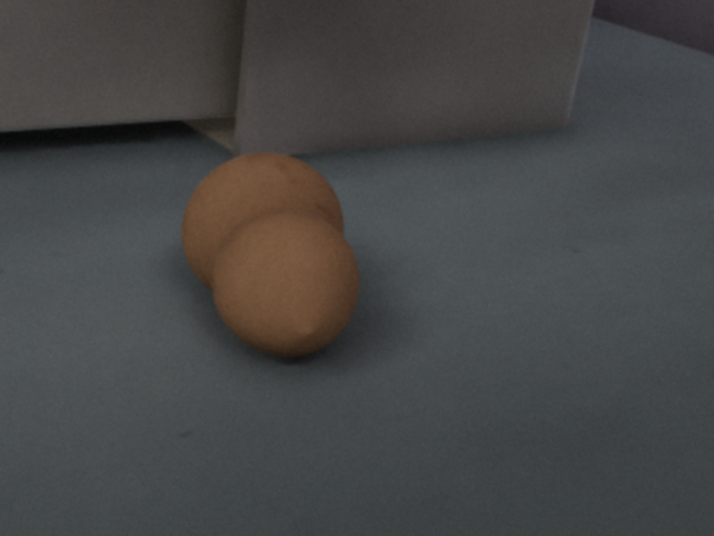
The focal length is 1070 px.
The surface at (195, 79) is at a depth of 36.4 cm.
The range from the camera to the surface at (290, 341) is 23.2 cm.
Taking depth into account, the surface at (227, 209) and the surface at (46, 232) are 7.0 cm apart.
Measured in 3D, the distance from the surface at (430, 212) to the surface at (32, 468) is 17.9 cm.
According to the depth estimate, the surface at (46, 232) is 29.2 cm from the camera.
